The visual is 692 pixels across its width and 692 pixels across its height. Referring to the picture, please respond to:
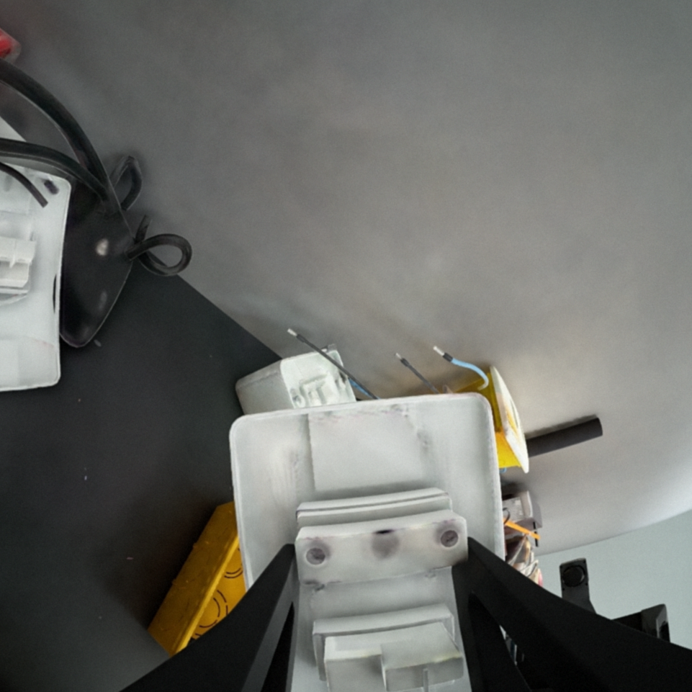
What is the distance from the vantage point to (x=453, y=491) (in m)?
0.105

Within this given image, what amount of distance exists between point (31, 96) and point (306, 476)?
0.206 metres

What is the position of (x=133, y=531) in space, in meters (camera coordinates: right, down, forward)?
(-0.116, 0.102, 0.157)

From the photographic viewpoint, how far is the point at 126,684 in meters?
0.105

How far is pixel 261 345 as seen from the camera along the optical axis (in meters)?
0.304

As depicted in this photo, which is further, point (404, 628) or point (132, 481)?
point (132, 481)

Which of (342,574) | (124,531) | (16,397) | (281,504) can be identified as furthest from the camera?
(124,531)

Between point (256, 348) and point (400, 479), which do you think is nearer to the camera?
point (400, 479)

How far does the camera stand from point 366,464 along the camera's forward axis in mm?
106

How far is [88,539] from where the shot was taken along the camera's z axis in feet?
0.438

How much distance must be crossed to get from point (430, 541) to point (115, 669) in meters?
0.188

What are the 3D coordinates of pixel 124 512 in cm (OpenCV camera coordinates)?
(-12.0, 9.1, 15.7)

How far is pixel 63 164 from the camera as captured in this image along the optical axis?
0.404 ft

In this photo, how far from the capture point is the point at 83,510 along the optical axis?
13.8 cm

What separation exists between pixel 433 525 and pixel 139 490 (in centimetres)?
17.1

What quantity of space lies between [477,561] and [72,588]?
18.4 cm

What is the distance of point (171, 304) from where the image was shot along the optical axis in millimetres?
235
